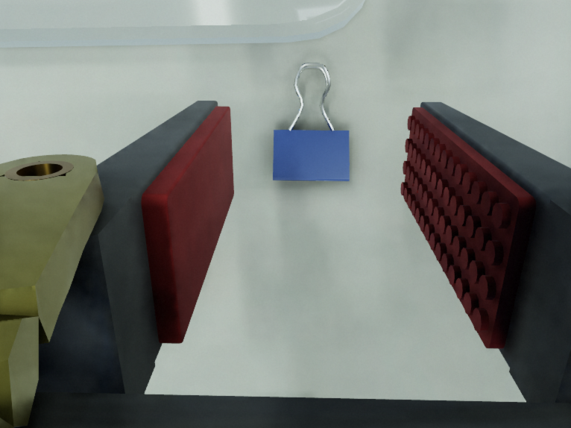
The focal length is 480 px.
**For this image, determine the depth of the blue binder clip at pixel <317, 156>. Answer in metres. No need to be exact.**
0.18

**Please report the distance between the lens and point <467, 323>. Answer in metres. No need to be exact.**
0.20

**Is point <241, 338> nearer the camera than point <294, 42>, or is it the reverse?**
point <294, 42>

